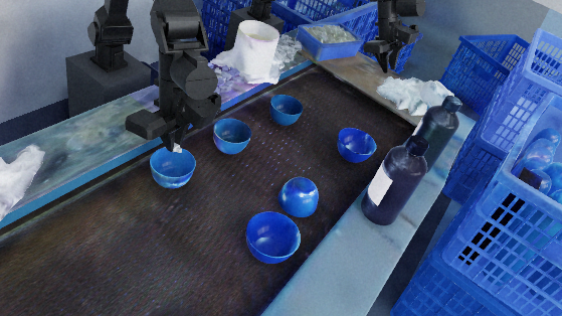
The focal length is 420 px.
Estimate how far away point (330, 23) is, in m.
1.488
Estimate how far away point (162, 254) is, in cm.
74.2
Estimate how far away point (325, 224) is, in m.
0.906
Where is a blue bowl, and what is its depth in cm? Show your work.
Location: (173, 169)
Edges: (150, 167), (194, 167)
Span in the image = 194 − 150 = 44 px
Actual span ≈ 8.6 cm
Distance = focal length × actual span ÷ span in the image = 420 × 8.6 ÷ 44 = 82.1 cm
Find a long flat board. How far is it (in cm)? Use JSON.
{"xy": [358, 72], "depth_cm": 139.9}
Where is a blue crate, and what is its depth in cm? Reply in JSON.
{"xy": [505, 109], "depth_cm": 200.4}
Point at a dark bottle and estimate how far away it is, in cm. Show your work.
Location: (381, 211)
Edges: (375, 176), (411, 196)
Span in the image = √((411 − 375)² + (196 − 176)²) = 41 px
Actual span ≈ 8.3 cm
Distance = focal length × actual span ÷ span in the image = 420 × 8.3 ÷ 41 = 85.0 cm
